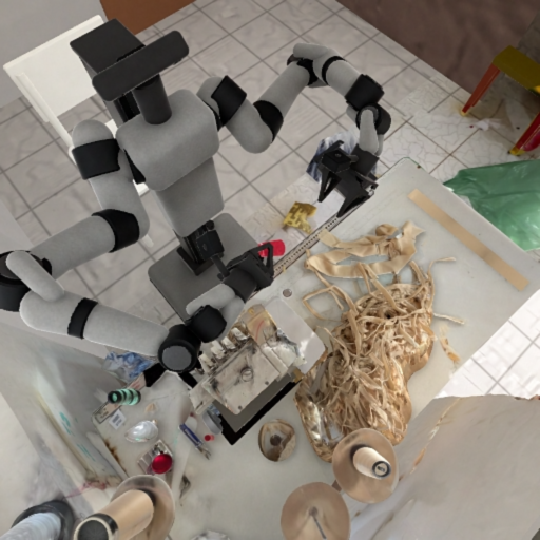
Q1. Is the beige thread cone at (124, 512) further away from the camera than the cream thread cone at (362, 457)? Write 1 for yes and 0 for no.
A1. 0

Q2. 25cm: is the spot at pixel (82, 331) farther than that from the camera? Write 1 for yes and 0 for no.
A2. 1

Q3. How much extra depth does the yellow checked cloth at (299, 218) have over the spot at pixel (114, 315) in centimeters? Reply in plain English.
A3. The depth of the yellow checked cloth at (299, 218) exceeds that of the spot at pixel (114, 315) by 133cm.

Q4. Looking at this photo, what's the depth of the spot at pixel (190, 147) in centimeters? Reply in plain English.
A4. In camera coordinates, the spot at pixel (190, 147) has a depth of 80cm.

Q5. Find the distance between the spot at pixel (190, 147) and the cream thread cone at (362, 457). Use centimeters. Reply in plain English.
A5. The 3D distance between the spot at pixel (190, 147) and the cream thread cone at (362, 457) comes to 69cm.

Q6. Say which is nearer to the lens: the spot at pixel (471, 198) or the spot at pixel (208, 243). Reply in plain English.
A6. Out of the spot at pixel (471, 198) and the spot at pixel (208, 243), closest to the camera is the spot at pixel (208, 243).

